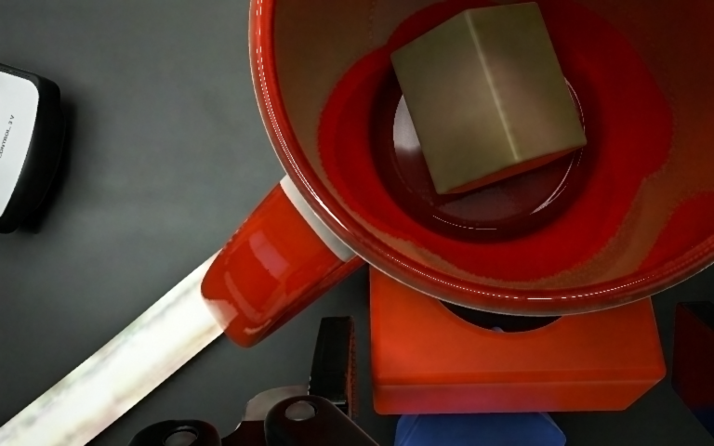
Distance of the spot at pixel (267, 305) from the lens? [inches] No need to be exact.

5

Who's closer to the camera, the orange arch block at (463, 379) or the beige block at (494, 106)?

orange arch block

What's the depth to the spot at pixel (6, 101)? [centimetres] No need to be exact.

21

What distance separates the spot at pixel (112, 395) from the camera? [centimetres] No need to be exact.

22

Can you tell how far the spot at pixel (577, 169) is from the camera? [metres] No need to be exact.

0.21

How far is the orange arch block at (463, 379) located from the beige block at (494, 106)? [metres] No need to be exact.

0.07

